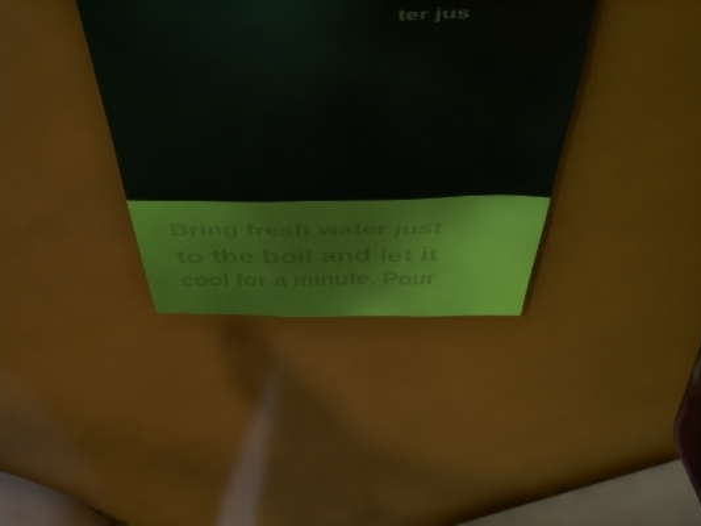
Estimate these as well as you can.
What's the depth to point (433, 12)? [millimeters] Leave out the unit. 101
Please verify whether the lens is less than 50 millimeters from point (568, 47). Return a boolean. false
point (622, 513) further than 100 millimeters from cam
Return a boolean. true
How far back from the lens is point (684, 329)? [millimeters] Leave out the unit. 152
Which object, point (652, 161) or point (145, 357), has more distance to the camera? point (145, 357)
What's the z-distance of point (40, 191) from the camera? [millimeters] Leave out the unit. 129
